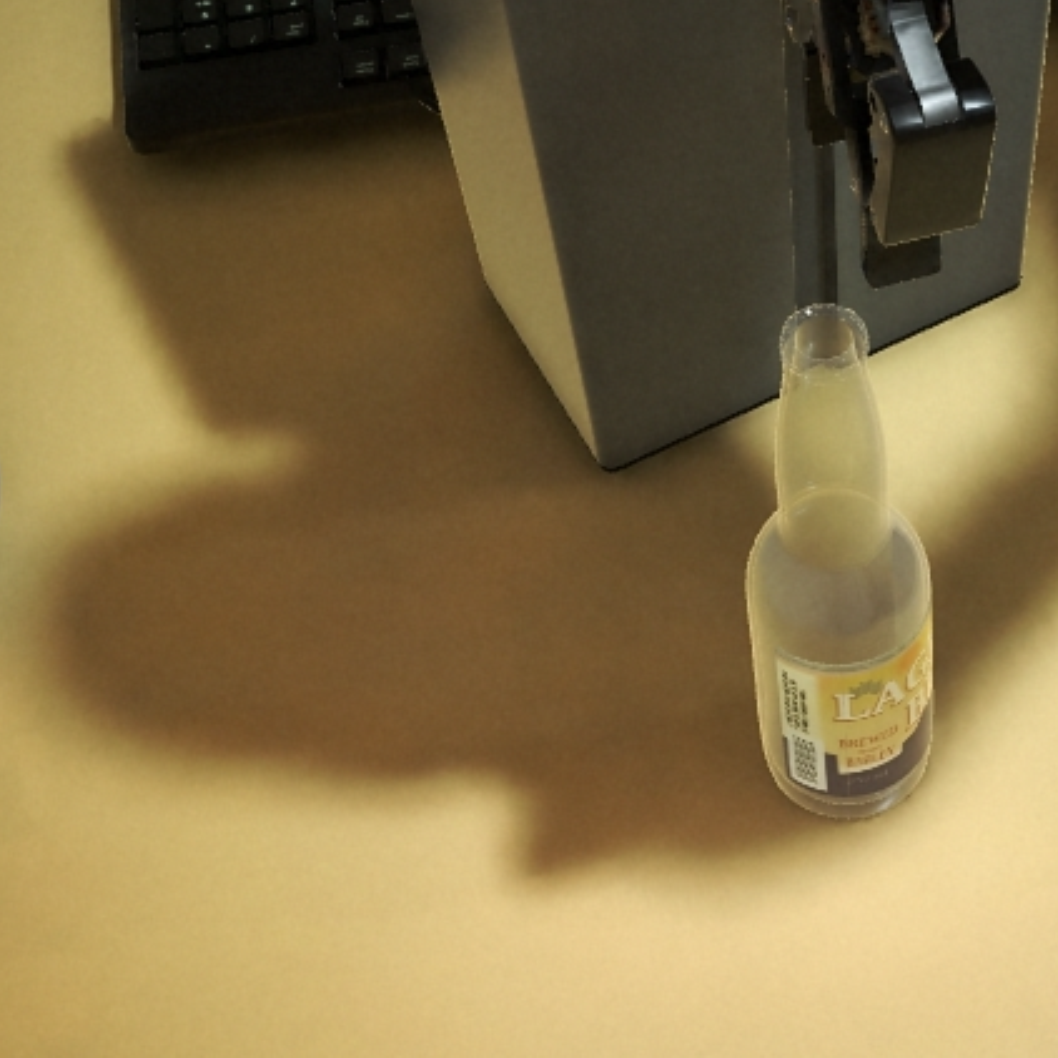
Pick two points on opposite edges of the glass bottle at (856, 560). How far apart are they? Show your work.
Actual size: about 5.8 cm
Endpoints: (750, 560), (927, 560)
Size in the image = 927 - 750 = 177 px
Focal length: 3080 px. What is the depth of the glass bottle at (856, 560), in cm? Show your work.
Depth = focal length * actual size / size in the image = 3080 * 5.8 / 177 = 100.9 cm
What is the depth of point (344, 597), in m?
1.16
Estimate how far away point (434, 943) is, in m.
1.08
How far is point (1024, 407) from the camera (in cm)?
119.1
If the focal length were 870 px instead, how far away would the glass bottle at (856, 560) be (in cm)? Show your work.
Depth = focal length * actual size / size in the image = 870 * 5.8 / 177 = 28.5 cm
